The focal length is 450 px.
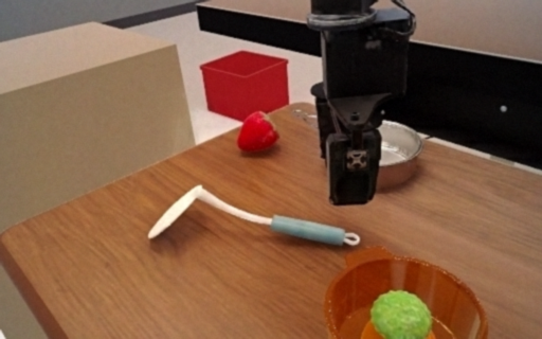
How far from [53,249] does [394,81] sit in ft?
0.977

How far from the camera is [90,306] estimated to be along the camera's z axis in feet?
1.034

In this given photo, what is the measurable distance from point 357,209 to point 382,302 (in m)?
0.156

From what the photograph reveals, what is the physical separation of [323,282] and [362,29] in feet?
0.565

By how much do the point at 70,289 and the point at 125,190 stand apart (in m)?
0.132

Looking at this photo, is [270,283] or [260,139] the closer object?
[270,283]

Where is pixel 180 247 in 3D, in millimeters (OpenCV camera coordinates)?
(-73, 62, 363)

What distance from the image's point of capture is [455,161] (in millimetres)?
445

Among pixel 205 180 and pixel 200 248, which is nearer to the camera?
pixel 200 248

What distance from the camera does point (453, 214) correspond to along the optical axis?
373mm

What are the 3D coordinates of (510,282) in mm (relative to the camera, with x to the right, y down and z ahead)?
(162, 76, 306)

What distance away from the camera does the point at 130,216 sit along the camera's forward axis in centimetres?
40.5

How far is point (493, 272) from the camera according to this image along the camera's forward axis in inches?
12.38

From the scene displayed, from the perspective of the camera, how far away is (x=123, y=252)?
36.3cm

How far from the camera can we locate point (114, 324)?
300 millimetres

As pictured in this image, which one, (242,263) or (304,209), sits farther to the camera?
(304,209)

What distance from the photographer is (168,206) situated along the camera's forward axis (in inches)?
16.33
